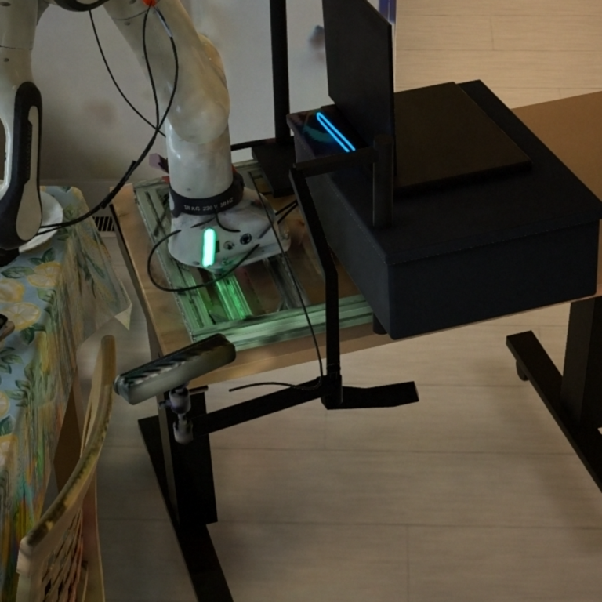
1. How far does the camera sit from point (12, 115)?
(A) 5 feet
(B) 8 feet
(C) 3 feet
B
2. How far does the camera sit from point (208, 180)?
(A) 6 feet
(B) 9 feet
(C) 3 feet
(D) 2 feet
B
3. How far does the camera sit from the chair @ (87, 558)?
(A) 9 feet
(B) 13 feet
A
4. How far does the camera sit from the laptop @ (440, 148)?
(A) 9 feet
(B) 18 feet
A
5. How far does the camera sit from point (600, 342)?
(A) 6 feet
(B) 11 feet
B
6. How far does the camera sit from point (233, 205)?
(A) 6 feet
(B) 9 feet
B
